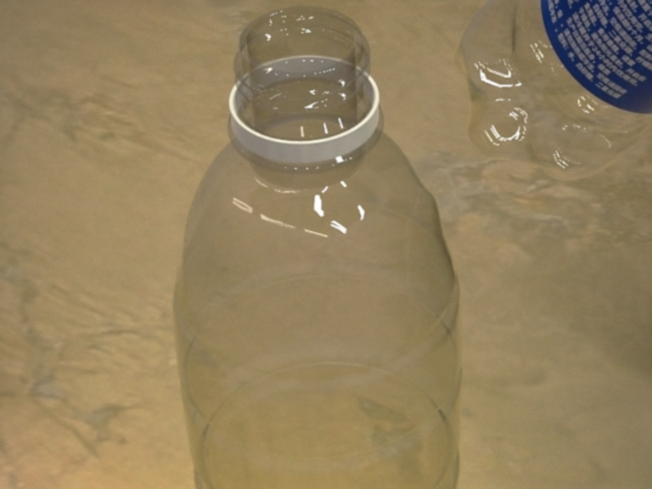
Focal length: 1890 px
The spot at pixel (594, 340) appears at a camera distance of 0.603 m.
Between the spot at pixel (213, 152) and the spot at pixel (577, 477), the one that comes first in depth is the spot at pixel (577, 477).
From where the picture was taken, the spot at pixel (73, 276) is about 0.635 m away.
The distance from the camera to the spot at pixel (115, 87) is 0.715 m.
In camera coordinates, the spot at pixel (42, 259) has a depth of 0.642 m.
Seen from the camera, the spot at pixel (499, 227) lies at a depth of 0.646 m.
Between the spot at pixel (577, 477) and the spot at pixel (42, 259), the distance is 0.200 m.
